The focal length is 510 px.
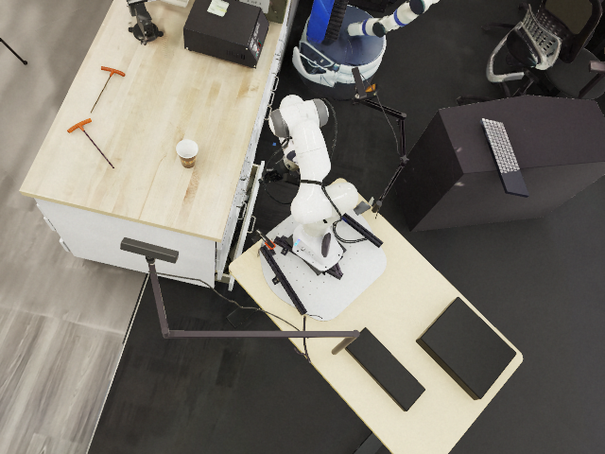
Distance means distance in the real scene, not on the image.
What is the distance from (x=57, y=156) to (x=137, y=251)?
80.9 cm

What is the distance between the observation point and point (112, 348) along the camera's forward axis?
103.97 inches

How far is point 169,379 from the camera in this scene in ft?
8.621

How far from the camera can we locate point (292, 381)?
2.727 meters

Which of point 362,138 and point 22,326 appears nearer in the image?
point 22,326

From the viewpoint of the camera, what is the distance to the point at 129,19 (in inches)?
95.29

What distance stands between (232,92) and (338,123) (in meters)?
1.255

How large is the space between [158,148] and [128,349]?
44.45 inches

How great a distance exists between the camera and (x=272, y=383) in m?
2.706

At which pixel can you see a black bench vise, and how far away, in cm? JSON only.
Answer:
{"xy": [142, 27], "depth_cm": 232.7}

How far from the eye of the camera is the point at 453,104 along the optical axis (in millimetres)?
3703

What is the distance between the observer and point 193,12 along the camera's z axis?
2312 mm

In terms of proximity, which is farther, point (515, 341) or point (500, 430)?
point (515, 341)

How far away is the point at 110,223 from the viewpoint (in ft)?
7.108

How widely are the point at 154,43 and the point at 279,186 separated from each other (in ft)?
3.774

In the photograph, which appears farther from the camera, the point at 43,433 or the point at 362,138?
the point at 362,138

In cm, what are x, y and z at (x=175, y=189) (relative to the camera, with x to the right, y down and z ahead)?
(-52.9, -15.5, 210.6)

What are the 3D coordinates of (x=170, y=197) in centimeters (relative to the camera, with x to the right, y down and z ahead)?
(-54.4, -12.3, 208.9)

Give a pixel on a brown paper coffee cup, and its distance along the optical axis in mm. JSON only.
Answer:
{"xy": [189, 148], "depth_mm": 2131}
